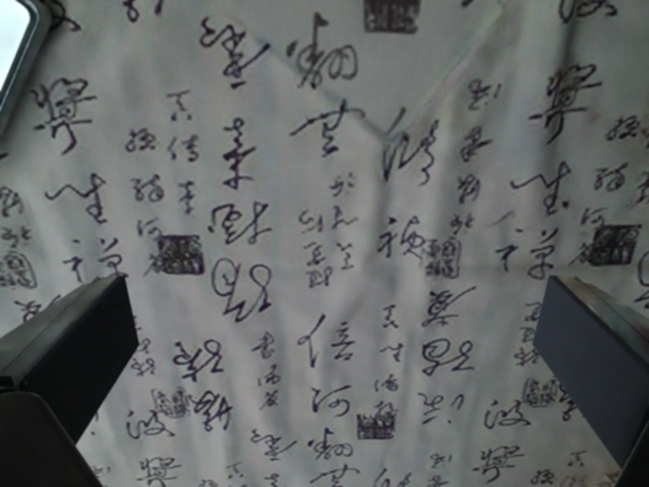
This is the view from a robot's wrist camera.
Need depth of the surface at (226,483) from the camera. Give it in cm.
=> approx. 38.9 cm
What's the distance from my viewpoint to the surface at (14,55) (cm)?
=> approx. 23.3 cm
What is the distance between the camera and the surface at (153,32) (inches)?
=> approx. 9.5 in
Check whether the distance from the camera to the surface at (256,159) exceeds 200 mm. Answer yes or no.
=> yes
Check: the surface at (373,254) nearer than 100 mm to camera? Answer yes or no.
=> no
